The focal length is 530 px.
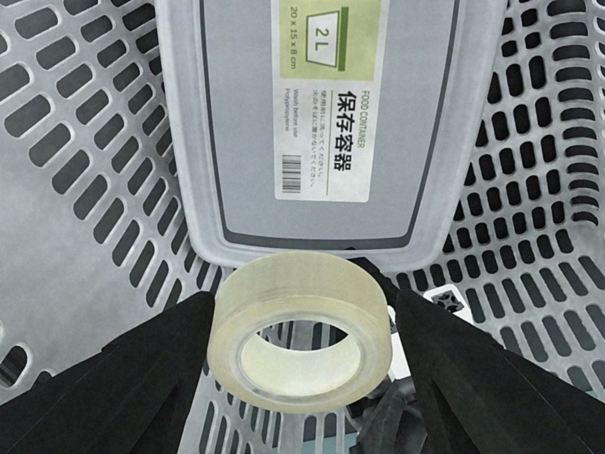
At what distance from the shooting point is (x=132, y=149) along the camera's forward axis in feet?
1.28

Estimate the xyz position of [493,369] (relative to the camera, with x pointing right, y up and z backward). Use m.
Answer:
(0.034, -0.025, -0.094)

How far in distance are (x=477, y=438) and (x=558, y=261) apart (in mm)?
361

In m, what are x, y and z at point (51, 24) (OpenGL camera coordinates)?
(-0.160, 0.129, -0.338)

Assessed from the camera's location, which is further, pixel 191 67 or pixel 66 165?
pixel 66 165

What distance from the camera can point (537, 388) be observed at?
0.09 meters

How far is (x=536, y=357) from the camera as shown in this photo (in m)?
0.52

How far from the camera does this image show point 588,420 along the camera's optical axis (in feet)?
0.26

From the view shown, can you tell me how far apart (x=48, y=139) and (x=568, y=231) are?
0.40 m

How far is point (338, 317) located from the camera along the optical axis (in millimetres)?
111

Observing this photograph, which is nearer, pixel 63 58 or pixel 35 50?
pixel 35 50

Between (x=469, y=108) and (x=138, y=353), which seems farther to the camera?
(x=469, y=108)

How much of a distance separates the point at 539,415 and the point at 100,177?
1.260ft

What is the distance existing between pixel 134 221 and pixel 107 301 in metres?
0.18

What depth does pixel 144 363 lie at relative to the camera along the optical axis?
96 mm

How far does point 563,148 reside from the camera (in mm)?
371

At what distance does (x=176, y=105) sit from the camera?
262 mm
